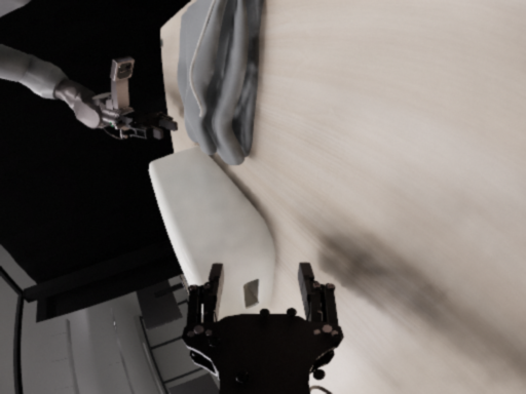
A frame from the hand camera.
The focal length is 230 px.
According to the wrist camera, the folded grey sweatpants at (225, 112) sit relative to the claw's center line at 0.12 meters up.
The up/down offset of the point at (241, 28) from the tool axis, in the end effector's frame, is 0.18 meters up.
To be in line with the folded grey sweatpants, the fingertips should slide 0.03 meters to the left.
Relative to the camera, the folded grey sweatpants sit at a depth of 0.18 meters.
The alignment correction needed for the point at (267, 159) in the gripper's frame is 0.01 meters to the right and 0.07 meters up.
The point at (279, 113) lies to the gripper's right.
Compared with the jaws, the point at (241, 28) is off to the left.
